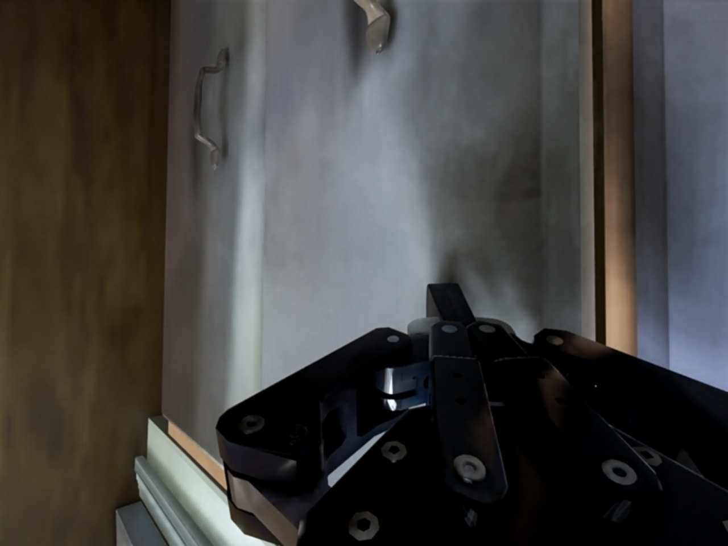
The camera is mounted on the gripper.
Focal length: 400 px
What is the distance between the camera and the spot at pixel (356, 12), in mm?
It's roughly 228 mm from the lens.
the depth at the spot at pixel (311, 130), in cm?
Roughly 26.0 cm.
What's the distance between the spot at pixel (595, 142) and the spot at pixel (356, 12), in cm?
It comes to 43.1 cm.
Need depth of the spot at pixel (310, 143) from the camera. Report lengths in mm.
Roughly 261 mm from the viewpoint.
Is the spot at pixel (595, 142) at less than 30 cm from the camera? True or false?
false
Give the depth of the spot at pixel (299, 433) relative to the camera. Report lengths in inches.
Depth: 3.2 in.
